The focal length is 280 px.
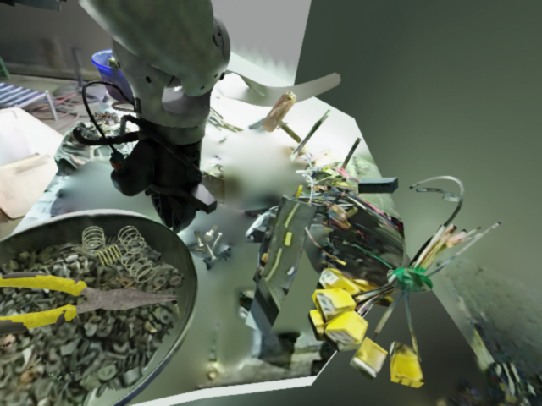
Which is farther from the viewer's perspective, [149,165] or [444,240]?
[149,165]

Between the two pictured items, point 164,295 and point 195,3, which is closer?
point 195,3

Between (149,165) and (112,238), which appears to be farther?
(112,238)

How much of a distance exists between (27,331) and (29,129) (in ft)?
6.203

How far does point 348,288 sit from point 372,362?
76 millimetres

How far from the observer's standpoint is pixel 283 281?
300 millimetres

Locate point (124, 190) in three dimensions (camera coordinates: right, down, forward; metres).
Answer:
(-0.163, -0.014, 0.312)

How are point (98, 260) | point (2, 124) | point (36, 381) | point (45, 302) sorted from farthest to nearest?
point (2, 124) > point (98, 260) > point (45, 302) > point (36, 381)

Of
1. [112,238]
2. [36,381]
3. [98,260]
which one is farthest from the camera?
[112,238]

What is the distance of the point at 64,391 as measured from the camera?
0.262 metres

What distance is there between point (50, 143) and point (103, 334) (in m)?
1.713

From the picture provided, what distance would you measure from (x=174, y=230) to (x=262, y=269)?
16.1 cm

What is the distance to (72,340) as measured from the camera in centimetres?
28.6

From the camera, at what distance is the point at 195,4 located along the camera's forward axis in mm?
205

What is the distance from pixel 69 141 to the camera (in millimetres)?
529

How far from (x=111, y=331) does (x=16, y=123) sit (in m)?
1.963

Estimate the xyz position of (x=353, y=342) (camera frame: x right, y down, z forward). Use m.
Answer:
(0.075, 0.127, 0.253)

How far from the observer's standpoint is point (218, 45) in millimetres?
288

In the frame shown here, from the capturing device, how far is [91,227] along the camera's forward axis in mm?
384

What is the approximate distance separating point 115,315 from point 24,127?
6.439ft

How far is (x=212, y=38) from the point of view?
244 mm

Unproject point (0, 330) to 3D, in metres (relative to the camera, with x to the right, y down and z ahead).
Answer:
(-0.254, 0.120, 0.263)

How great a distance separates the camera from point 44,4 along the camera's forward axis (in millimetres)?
480
